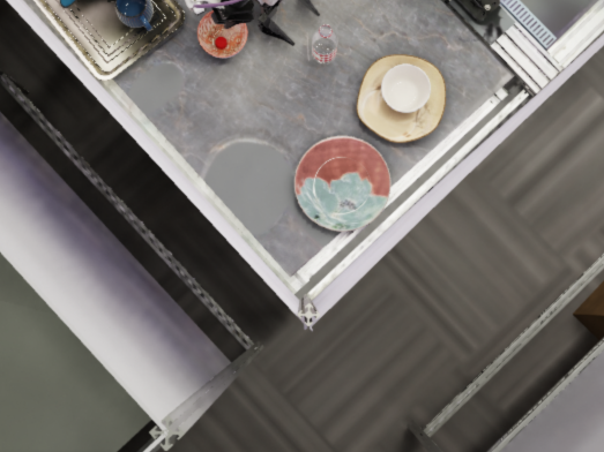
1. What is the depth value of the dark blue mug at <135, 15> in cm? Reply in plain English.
The z-distance from the camera to the dark blue mug at <135, 15> is 188 cm.
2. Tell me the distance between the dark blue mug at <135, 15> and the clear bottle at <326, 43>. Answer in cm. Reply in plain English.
Straight-line distance, the dark blue mug at <135, 15> to the clear bottle at <326, 43>: 44 cm.
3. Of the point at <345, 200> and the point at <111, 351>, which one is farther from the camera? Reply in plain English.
Looking at the point at <111, 351> and the point at <345, 200>, the one further back is the point at <345, 200>.
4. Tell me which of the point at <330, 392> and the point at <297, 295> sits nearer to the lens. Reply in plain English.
Comparing how far the point at <330, 392> and the point at <297, 295> are from the camera, the nearer is the point at <297, 295>.
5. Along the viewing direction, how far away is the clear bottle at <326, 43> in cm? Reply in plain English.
The distance from the camera to the clear bottle at <326, 43> comes out to 180 cm.
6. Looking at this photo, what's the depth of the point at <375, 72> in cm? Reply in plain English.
In camera coordinates, the point at <375, 72> has a depth of 192 cm.
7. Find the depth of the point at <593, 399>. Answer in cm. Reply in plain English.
Looking through the camera, the point at <593, 399> is about 168 cm away.
